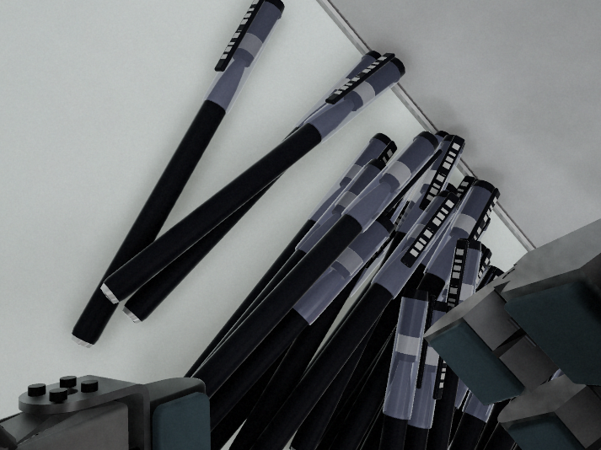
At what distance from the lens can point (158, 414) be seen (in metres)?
0.138

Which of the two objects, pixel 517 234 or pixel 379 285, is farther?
pixel 517 234

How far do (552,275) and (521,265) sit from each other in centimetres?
3.4

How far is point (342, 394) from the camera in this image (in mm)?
236

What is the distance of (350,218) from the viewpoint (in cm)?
21.7

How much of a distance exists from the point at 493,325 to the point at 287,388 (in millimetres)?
94

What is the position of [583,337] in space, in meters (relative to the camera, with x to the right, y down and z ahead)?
(0.052, 0.021, 0.107)

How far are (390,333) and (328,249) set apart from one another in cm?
6.1

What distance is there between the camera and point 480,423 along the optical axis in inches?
10.15

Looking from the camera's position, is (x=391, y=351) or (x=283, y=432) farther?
(x=391, y=351)

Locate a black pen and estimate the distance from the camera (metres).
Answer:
(211, 372), 0.191 metres

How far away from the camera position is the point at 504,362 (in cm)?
14.5

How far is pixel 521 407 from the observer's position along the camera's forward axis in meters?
0.162

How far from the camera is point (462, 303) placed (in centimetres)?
16.5

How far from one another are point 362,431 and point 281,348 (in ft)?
0.172

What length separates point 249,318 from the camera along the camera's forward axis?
201 mm

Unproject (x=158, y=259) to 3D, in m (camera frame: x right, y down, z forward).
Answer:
(-0.049, 0.012, 0.192)

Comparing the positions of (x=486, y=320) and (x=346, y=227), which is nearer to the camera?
(x=486, y=320)
